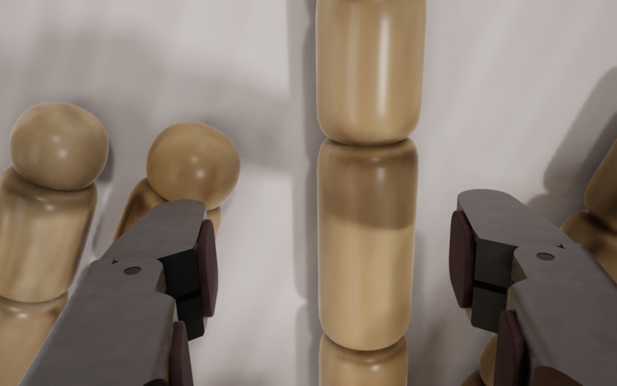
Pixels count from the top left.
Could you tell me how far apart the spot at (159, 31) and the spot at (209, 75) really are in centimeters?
3.2 cm.

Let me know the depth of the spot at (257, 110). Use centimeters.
29.1 cm.

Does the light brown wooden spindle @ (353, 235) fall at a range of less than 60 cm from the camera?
Yes.

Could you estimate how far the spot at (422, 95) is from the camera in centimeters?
25.1 cm.

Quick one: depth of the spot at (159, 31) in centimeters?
28.2 cm.

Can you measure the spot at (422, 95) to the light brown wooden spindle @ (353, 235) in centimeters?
6.9 cm.

